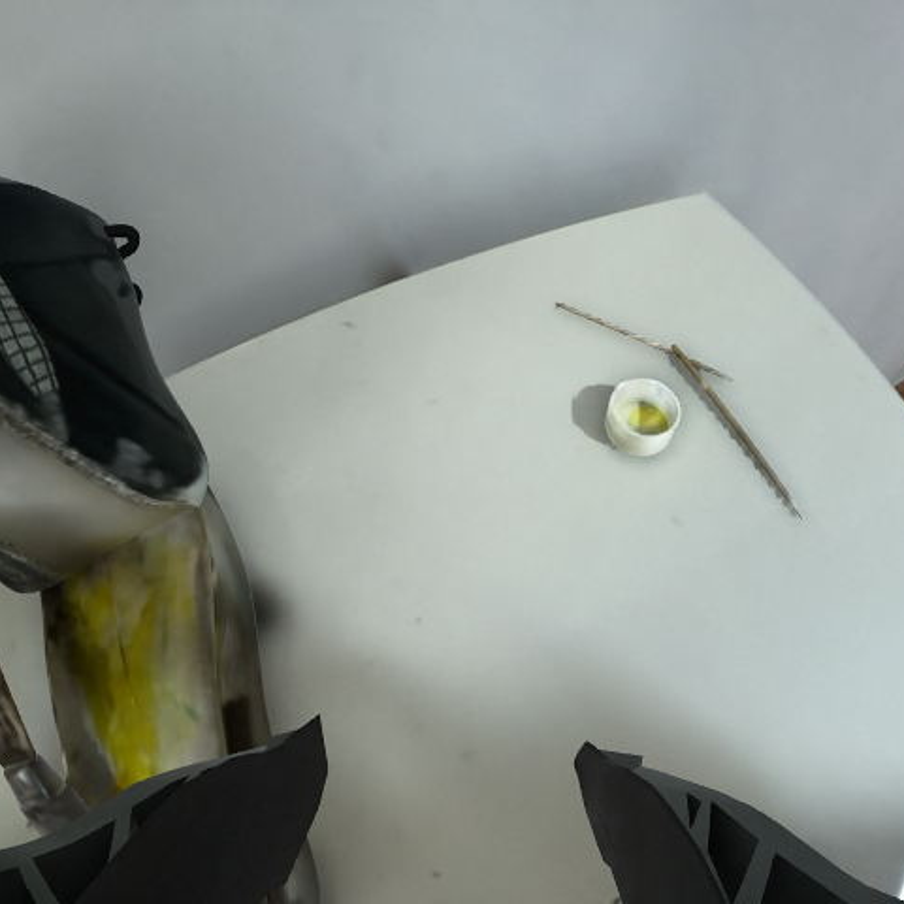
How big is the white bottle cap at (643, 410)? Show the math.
Real size ≈ 3.5 cm
Opposite edges: (623, 451), (658, 382)
Size in the image = √((658 − 623)² + (451 − 382)²) = 77 px
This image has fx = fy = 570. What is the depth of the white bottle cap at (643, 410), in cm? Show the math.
Depth = focal length × real size / size in the image = 570 × 3.5 / 77 = 25.9 cm
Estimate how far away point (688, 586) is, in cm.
21.5
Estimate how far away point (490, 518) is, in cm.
23.0
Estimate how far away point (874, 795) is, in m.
0.17
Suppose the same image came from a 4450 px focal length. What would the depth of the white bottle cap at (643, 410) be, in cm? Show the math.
Depth = focal length × real size / size in the image = 4450 × 3.5 / 77 = 202.3 cm
